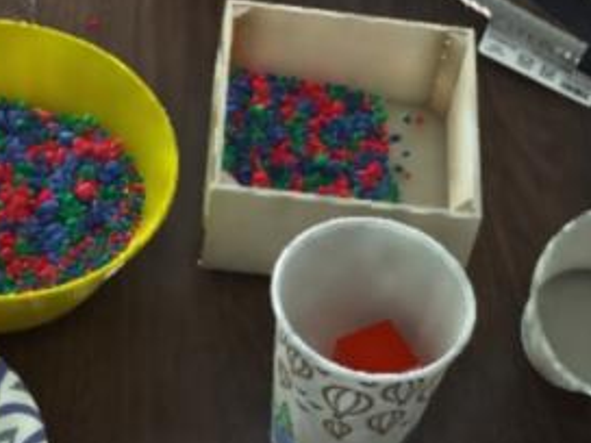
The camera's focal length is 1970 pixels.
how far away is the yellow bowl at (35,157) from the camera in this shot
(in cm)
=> It's 99.4 cm away.
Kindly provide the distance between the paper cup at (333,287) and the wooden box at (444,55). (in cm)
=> That's roughly 19.9 cm.
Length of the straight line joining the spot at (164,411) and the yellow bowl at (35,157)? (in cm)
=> Approximately 15.3 cm.
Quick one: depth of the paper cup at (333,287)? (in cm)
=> Approximately 89.7 cm.
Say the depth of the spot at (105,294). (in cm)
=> 97.0 cm from the camera.
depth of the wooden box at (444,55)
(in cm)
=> 104.5 cm, roughly.
